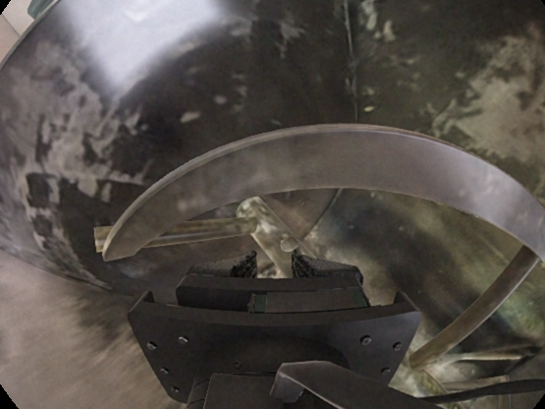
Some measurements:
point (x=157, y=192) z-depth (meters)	0.079
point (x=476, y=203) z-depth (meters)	0.069
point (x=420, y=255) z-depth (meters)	0.275
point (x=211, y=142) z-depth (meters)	0.172
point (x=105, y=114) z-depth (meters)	0.105
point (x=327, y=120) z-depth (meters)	0.239
